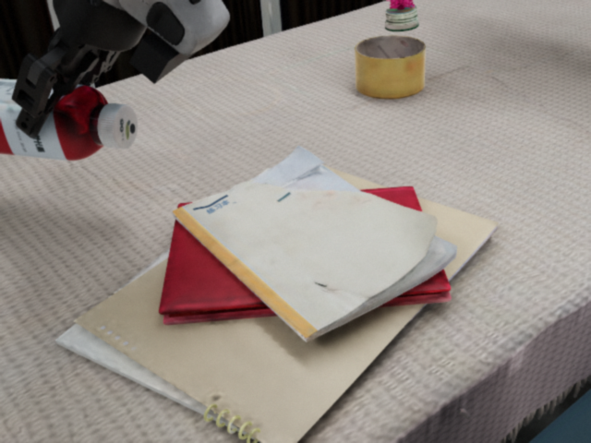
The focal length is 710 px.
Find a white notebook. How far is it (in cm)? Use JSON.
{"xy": [344, 233], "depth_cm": 58.0}
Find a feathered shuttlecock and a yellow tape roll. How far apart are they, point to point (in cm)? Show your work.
Feathered shuttlecock: pixel (401, 22), depth ≈ 85.5 cm
Yellow tape roll: pixel (393, 67), depth ≈ 86.4 cm
Offset in the image plane ≈ 5.3 cm
Depth offset = 86.4 - 85.5 = 0.9 cm
Distance = sqrt(offset in the image plane^2 + depth offset^2) = sqrt(5.3^2 + 0.9^2) = 5.4 cm
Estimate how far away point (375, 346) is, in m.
0.51
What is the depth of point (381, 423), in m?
0.46
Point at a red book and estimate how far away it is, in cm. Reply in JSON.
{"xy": [188, 281], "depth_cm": 55.7}
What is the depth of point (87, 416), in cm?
48.1
